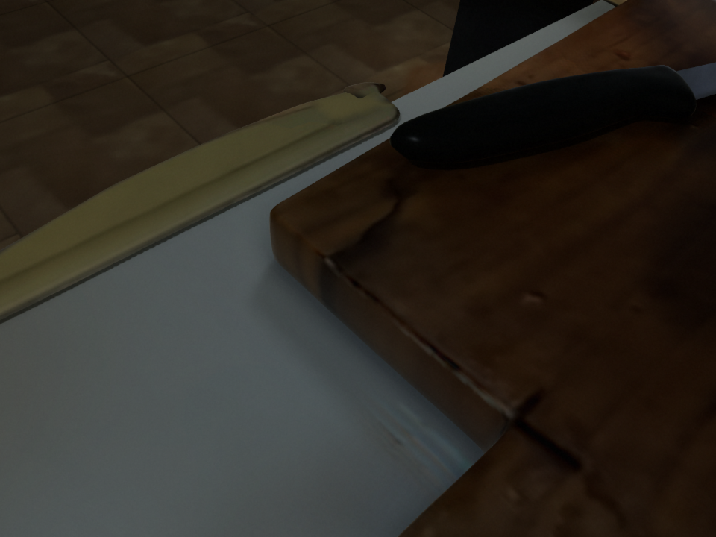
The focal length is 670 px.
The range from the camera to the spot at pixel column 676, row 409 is 19 centimeters.
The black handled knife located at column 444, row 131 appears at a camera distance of 24 centimeters.
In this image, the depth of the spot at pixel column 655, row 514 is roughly 17 centimeters.
